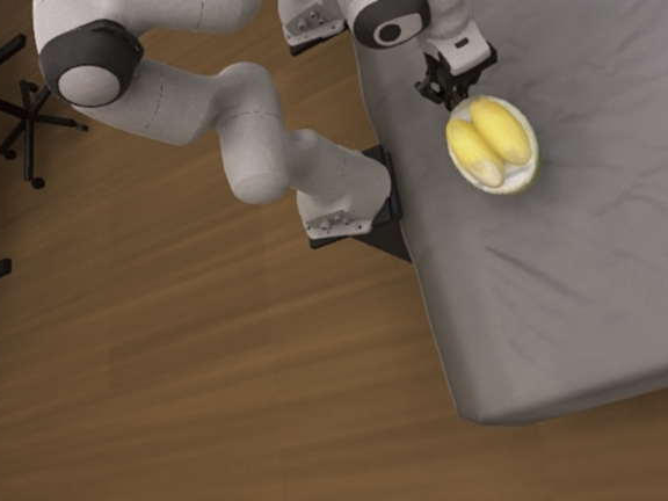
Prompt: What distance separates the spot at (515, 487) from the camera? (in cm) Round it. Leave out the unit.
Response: 158

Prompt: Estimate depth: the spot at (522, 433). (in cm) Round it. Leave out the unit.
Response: 160

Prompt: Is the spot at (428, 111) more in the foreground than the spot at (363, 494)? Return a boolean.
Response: true

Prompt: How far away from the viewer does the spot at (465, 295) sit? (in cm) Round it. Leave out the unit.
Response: 121

